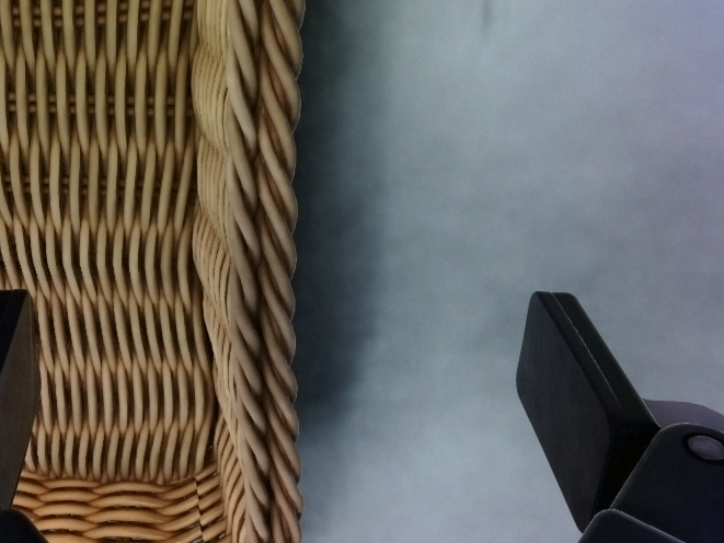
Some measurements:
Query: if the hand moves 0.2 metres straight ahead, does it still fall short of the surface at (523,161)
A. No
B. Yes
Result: A. No
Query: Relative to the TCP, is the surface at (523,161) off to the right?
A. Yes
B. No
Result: A. Yes
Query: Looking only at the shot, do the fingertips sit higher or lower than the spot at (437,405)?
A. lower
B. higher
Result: B. higher
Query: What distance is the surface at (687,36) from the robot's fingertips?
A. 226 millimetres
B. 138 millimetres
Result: B. 138 millimetres
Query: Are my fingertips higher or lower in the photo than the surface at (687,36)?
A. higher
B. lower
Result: B. lower
